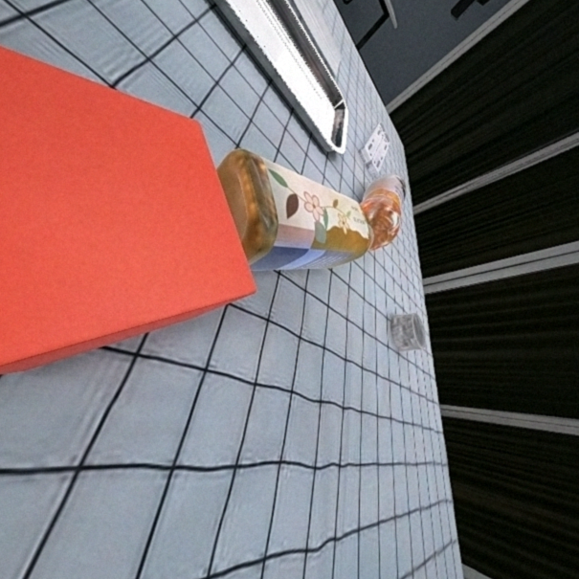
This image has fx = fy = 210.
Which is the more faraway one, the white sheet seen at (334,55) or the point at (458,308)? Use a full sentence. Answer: For the white sheet seen at (334,55) versus the point at (458,308), the deeper object is the point at (458,308).
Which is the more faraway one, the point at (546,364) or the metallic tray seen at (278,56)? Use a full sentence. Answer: For the point at (546,364) versus the metallic tray seen at (278,56), the deeper object is the point at (546,364).
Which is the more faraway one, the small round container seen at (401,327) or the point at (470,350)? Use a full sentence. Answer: For the small round container seen at (401,327) versus the point at (470,350), the deeper object is the point at (470,350).
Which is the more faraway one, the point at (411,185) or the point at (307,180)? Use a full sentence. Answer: For the point at (411,185) versus the point at (307,180), the deeper object is the point at (411,185).
